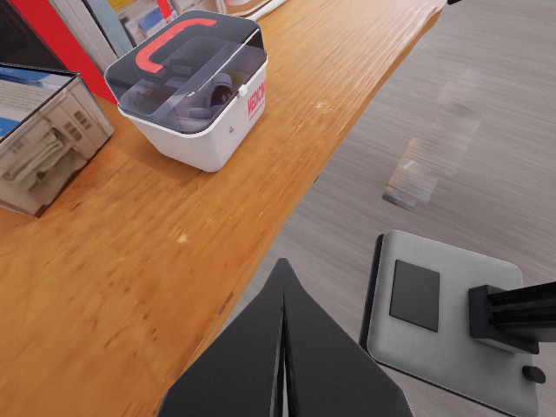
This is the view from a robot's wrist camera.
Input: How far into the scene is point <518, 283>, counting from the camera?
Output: approximately 78.9 cm
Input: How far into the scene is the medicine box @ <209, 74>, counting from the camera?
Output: approximately 28.5 cm
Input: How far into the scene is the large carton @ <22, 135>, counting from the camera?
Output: approximately 31.5 cm
